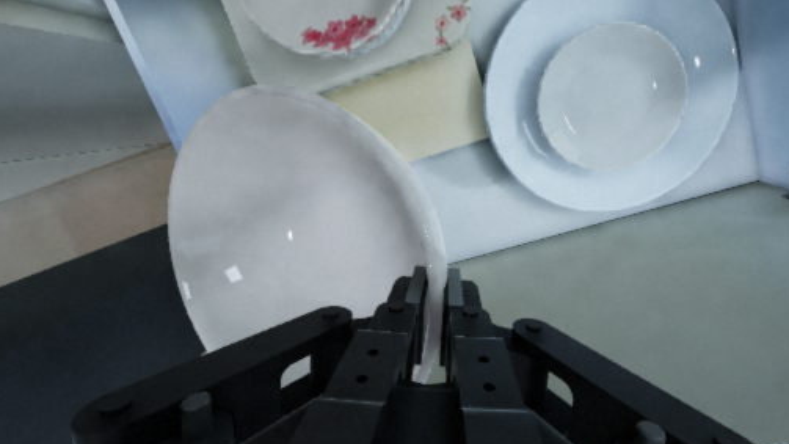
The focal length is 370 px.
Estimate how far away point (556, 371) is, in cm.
9.3
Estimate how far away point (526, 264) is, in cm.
42.5
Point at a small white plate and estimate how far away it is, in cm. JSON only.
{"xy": [607, 120], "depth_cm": 40.9}
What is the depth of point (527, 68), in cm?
41.8
